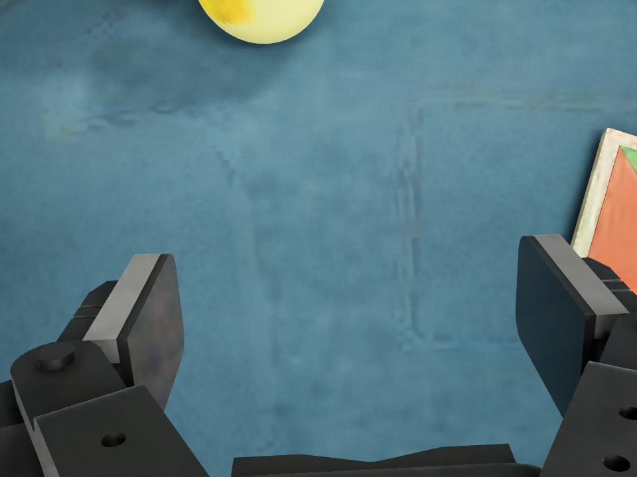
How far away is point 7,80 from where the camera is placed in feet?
1.383

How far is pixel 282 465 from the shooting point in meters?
0.084

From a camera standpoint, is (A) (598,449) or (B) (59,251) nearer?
(A) (598,449)

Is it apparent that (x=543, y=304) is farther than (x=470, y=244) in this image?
No

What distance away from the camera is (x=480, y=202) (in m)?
0.396

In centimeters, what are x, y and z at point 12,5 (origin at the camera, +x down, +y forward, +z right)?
(-13.2, 43.3, -17.2)

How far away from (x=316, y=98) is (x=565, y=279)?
0.999ft

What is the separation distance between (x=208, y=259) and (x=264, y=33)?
118mm

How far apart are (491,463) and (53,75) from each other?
0.395 m

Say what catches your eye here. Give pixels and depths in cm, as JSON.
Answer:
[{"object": "tangram board", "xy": [598, 194], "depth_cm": 38.6}, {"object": "orange triangle tile", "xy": [629, 214], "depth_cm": 38.3}]

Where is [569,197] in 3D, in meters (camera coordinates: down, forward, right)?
(-0.022, 0.395, 0.131)

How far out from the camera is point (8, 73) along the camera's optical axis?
1.387 feet

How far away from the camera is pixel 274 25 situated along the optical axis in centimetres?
38.0

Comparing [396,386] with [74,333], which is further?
[396,386]

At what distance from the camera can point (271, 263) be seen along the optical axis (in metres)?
0.392

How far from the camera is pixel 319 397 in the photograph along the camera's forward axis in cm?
37.4

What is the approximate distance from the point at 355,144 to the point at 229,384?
14.1cm

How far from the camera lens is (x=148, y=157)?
40.8 centimetres
